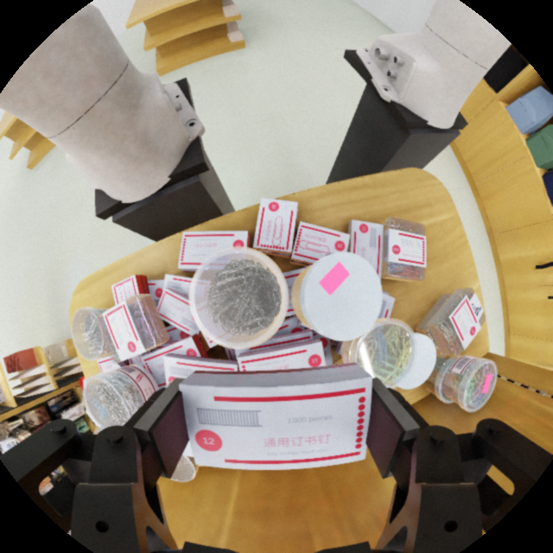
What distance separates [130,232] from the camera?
3.981 feet

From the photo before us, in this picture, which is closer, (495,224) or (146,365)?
(146,365)

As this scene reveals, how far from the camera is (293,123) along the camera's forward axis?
1.230 m

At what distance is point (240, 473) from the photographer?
206 millimetres

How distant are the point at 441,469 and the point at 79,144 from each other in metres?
0.286

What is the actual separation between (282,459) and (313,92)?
1.826m

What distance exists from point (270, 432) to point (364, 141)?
20.06 inches

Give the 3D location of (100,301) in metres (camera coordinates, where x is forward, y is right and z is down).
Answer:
(0.244, -0.238, 0.034)

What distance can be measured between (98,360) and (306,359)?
247mm

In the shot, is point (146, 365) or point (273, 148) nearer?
point (146, 365)

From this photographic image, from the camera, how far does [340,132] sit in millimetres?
1225

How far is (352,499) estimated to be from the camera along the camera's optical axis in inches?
5.02

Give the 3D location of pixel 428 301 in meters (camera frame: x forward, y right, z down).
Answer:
(0.240, 0.189, 0.031)

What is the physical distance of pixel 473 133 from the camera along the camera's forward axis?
3.036 feet

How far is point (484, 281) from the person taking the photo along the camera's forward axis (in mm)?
1178

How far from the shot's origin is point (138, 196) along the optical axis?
23.3cm

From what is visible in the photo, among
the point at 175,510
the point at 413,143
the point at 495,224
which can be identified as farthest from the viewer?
the point at 495,224
